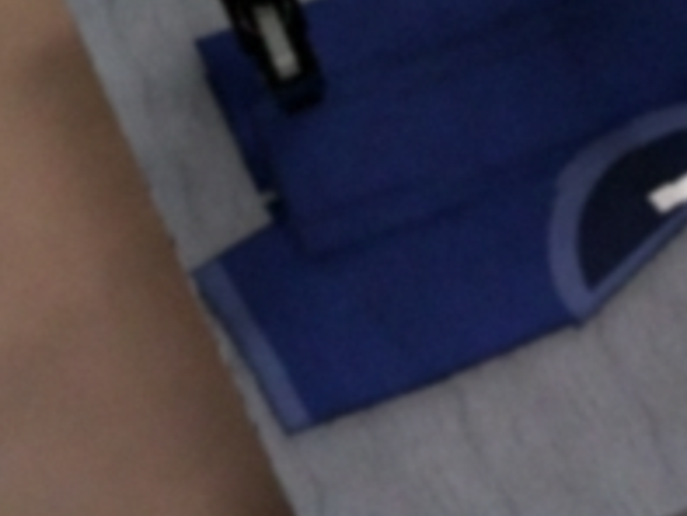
Distance of the spot at pixel x=266, y=503 from the lens?
A) 1.07 m B) 0.73 m
A)
Q: distance between the spot at pixel x=172, y=420 and the board near x=612, y=434?
A) 0.24 m B) 0.38 m C) 0.59 m D) 0.93 m
A)
Less than 2 m between the lens and the board near x=612, y=434?
A) No B) Yes
B)
Work out how far the spot at pixel x=36, y=305 is from the camera's viewpoint.
A) 1.14 m B) 8.40 m C) 2.22 m D) 4.32 m
A)
Find the real distance, not the image one, between the spot at pixel x=40, y=475 and the spot at pixel x=650, y=486.
A) 0.48 m B) 0.71 m C) 0.22 m D) 0.32 m
D)
Depth of the spot at pixel x=193, y=343 from the viewer?
A) 1.12 m B) 2.42 m C) 5.23 m
A)
